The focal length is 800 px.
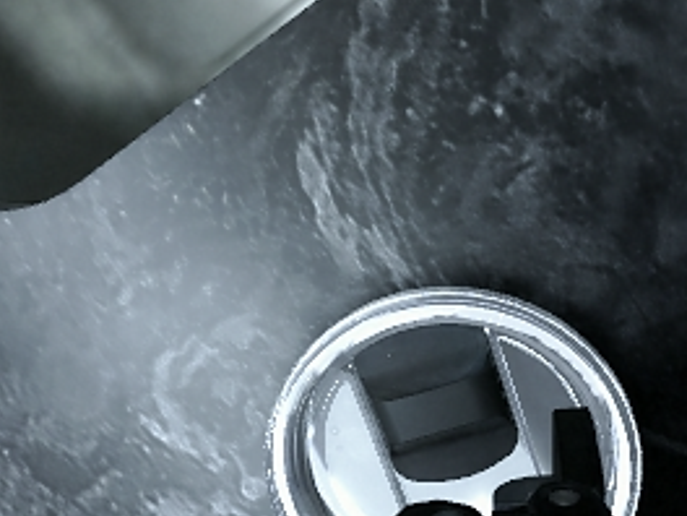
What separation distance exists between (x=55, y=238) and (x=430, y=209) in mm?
91

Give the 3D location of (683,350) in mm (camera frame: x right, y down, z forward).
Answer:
(83, 22, 183)

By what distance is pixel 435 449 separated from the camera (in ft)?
0.63

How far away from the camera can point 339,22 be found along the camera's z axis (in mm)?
187

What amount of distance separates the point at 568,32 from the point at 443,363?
81 millimetres

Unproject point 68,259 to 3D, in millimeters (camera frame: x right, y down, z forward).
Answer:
(-64, 1, 214)

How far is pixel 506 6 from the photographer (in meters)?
0.18

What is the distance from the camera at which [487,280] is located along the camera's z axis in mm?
191

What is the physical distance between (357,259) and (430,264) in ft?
0.06

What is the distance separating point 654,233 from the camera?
0.587 ft

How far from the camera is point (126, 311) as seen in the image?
21.4cm

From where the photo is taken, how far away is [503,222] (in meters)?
0.19

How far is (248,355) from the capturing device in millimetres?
209

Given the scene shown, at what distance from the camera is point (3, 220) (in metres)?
0.22

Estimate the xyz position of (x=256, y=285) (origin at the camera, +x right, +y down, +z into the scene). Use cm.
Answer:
(-2.0, 0.7, 20.5)
